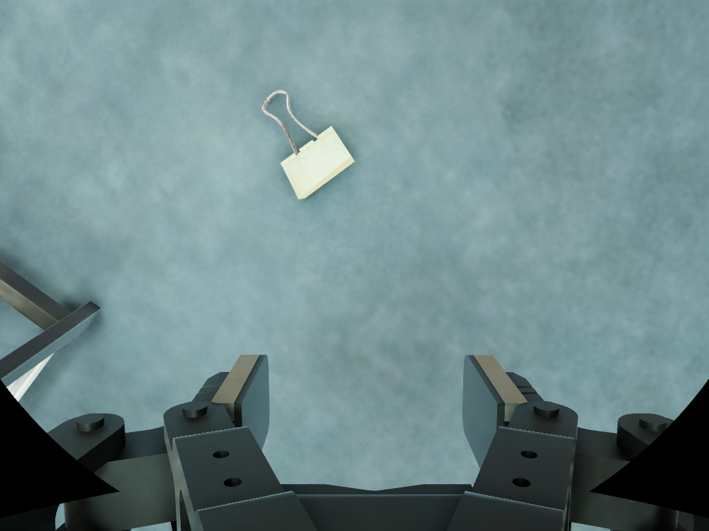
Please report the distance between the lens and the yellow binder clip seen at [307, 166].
32.0 centimeters.
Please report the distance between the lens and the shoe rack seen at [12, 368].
25.1 centimeters.
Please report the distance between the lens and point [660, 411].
35.2 centimeters.
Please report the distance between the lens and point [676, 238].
33.5 centimeters.
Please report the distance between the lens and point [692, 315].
34.2 centimeters.
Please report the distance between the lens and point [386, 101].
32.2 centimeters.
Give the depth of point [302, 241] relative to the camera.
33.5 centimeters.
